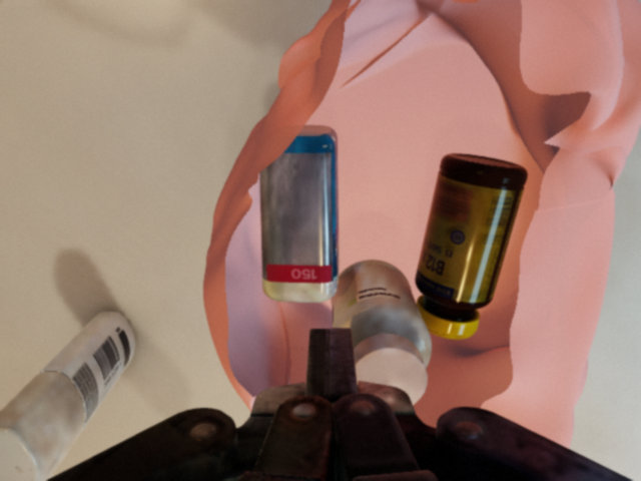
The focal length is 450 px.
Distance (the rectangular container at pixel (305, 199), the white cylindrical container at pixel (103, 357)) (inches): 7
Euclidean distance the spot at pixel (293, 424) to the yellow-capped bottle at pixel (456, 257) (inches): 8
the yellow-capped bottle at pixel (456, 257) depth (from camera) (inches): 10
